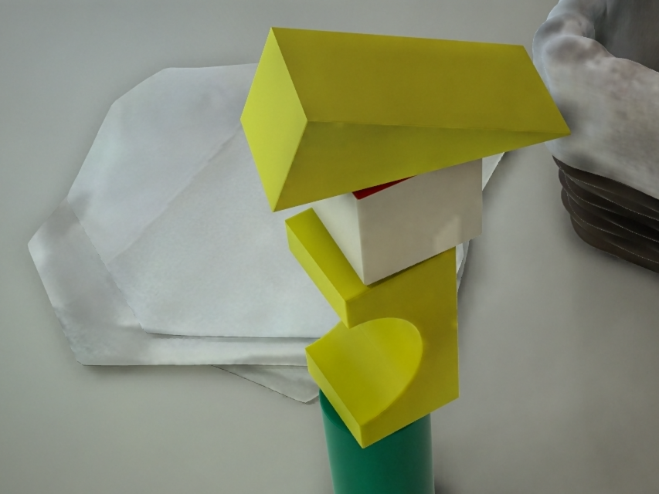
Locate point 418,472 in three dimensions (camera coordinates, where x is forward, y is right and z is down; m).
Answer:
(0.395, 0.024, 0.060)

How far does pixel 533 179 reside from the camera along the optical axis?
0.504 metres

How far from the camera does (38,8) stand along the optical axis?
58.3 cm

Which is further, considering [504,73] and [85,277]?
[85,277]

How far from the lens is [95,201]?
1.668ft

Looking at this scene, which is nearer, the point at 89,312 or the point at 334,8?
the point at 89,312

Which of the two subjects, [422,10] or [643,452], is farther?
[422,10]

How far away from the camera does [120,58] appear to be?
0.560m

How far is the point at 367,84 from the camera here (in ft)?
0.982

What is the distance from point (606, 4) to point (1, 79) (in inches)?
9.43

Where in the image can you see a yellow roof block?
[368, 133]

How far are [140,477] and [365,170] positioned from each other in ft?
0.578

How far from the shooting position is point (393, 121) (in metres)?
0.293

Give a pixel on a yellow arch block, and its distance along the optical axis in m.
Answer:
(380, 361), 0.369 m

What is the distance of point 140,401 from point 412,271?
157 mm

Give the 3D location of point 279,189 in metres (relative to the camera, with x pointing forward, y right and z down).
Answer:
(0.299, -0.010, -0.012)

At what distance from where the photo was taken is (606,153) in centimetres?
43.4

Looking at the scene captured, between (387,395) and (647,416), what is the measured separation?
0.111 m

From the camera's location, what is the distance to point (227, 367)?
18.26 inches
